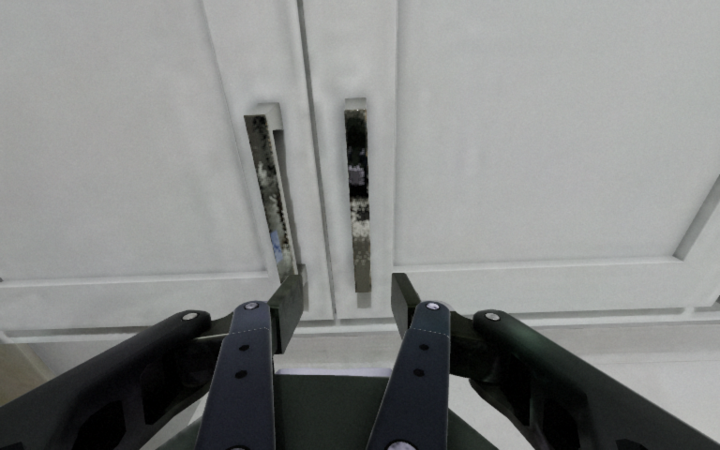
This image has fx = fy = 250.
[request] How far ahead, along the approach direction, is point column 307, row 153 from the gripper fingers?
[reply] 6.0 centimeters
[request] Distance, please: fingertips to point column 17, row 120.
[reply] 27.5 centimeters
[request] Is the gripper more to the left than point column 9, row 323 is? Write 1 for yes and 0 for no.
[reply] 0
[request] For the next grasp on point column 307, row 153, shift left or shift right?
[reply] left
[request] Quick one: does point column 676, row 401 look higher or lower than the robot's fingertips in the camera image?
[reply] lower
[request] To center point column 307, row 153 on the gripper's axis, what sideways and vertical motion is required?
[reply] 3.3 centimeters left, then 8.2 centimeters up
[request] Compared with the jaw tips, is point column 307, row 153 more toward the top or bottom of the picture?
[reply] top
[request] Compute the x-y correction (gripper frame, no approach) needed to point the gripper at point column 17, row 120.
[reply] 24.6 centimeters left, then 10.5 centimeters up
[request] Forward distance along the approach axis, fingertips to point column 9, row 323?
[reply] 10.7 centimeters
